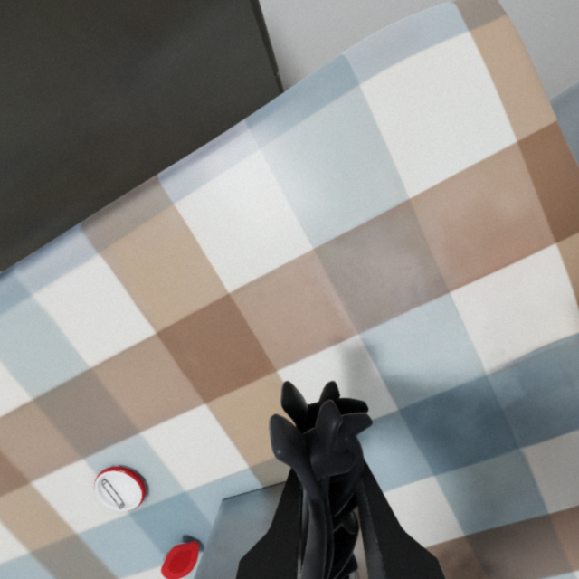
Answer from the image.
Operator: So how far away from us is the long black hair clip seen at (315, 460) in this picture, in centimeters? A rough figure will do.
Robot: 6 cm
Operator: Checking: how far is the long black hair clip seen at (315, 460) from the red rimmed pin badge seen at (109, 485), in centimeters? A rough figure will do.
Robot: 24 cm
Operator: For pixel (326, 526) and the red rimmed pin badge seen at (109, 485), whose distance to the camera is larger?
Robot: the red rimmed pin badge seen at (109, 485)
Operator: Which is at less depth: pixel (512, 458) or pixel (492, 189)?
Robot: pixel (492, 189)
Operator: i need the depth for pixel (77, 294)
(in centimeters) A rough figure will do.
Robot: 17 cm
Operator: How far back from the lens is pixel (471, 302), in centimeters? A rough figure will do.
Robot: 12 cm
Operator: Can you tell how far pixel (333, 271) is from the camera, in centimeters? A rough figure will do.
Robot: 13 cm
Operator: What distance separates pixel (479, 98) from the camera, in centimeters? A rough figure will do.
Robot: 9 cm
